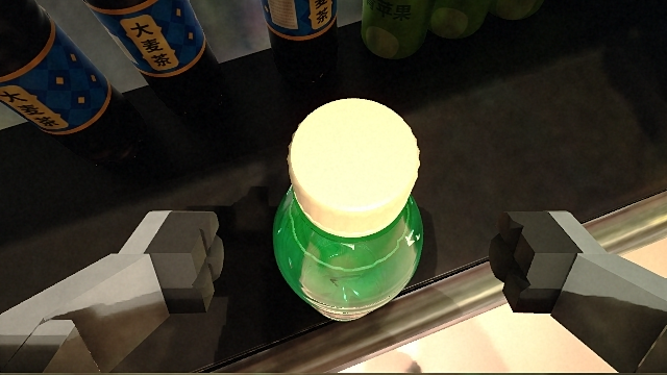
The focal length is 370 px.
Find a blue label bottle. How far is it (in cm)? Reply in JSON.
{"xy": [29, 46], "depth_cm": 21.9}
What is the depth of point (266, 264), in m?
0.312
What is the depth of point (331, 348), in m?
0.300
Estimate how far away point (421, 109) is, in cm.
36.2
